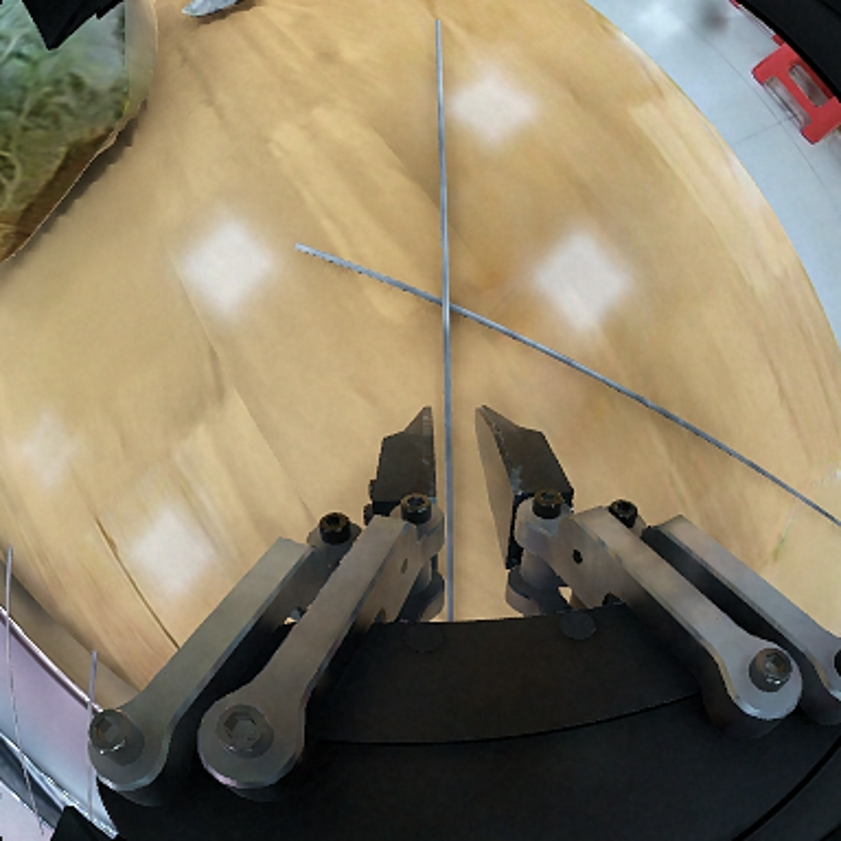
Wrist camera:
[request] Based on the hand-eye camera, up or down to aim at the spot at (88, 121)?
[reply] up
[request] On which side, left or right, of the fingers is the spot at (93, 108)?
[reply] left
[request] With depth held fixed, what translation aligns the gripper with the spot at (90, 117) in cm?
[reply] left 17.1 cm, then up 14.1 cm
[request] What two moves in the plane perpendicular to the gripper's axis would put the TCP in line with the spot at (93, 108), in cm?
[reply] left 16.8 cm, then up 14.5 cm
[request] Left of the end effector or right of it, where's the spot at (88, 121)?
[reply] left
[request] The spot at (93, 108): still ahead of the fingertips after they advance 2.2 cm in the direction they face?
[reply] yep
